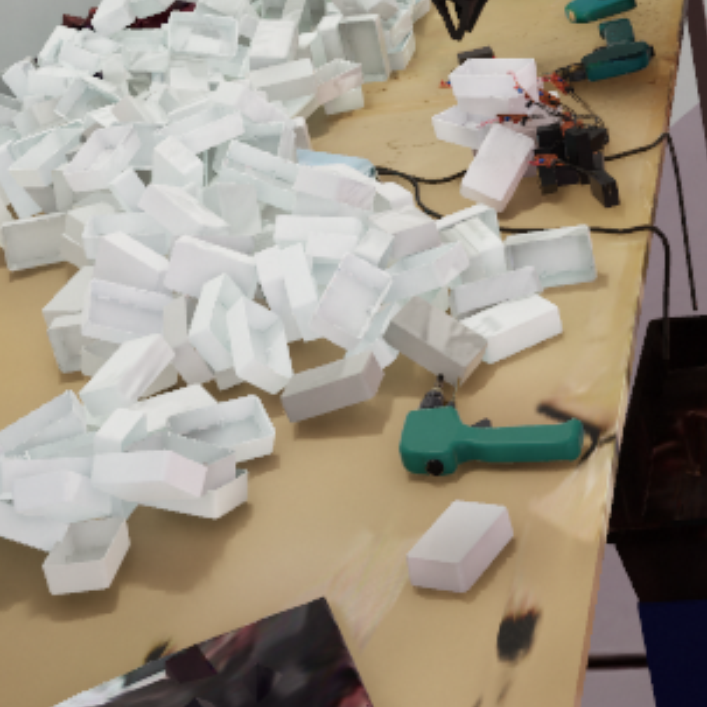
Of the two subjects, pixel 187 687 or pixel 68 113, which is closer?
pixel 187 687

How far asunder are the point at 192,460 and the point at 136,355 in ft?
0.769

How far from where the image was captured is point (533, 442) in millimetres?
1861

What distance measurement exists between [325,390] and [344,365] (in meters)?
0.036

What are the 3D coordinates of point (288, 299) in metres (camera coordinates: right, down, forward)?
(-0.065, -0.054, 2.135)

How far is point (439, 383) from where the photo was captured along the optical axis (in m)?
2.011

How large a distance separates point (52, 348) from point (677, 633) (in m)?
0.717

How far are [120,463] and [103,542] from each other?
0.295 ft

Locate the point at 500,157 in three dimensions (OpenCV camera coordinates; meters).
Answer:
(0.164, -0.218, 2.372)

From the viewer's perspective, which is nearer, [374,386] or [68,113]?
[374,386]

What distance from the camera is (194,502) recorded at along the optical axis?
188.5cm

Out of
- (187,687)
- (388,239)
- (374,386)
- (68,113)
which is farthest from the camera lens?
(68,113)

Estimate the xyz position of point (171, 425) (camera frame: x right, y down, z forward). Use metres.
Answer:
(-0.166, 0.066, 1.983)

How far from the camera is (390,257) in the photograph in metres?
2.193

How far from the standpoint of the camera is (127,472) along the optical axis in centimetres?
183.7

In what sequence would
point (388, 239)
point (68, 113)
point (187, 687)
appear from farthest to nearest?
point (68, 113) → point (388, 239) → point (187, 687)

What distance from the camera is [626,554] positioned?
222.0cm

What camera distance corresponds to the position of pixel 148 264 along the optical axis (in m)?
2.189

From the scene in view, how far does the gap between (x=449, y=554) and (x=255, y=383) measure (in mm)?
412

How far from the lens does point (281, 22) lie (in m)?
2.786

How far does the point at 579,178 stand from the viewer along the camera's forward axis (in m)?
2.398

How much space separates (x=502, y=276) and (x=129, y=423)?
1.382ft
